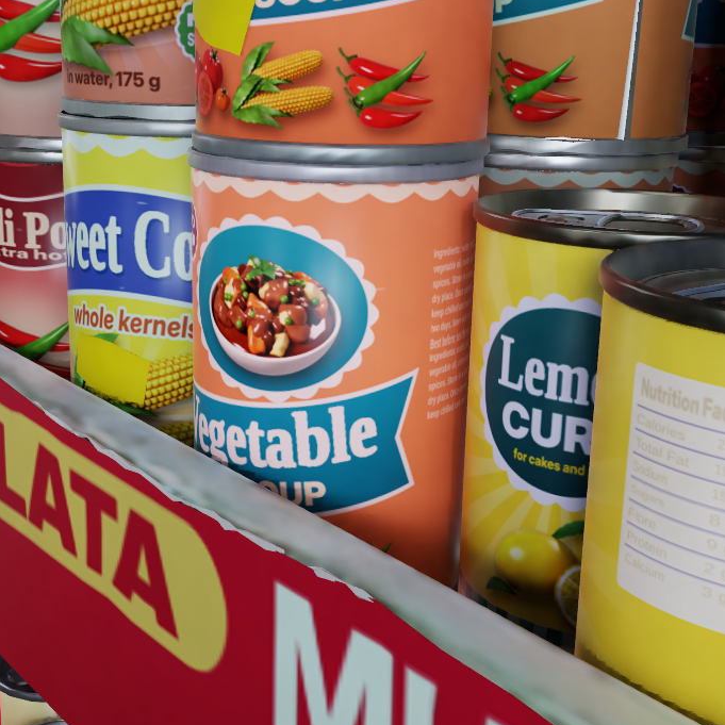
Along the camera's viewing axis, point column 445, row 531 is 22 cm out.
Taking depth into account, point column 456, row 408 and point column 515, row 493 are 3 cm apart.
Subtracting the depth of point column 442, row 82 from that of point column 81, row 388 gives 6 cm.
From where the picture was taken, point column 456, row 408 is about 21 cm away.
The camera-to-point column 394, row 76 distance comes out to 19 cm.
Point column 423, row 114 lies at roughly 19 cm from the camera.
